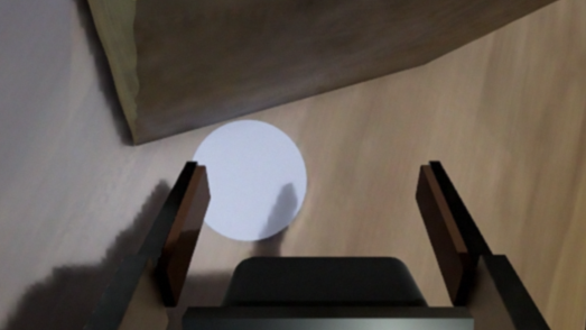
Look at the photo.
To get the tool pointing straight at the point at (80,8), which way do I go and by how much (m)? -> left 0.135, up 0.029
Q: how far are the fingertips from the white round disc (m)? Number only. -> 0.122
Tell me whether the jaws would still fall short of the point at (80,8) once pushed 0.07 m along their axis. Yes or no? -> Yes
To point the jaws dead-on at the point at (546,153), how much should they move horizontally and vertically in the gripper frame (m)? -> right 0.214, down 0.115
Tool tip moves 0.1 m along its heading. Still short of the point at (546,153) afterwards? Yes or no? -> Yes
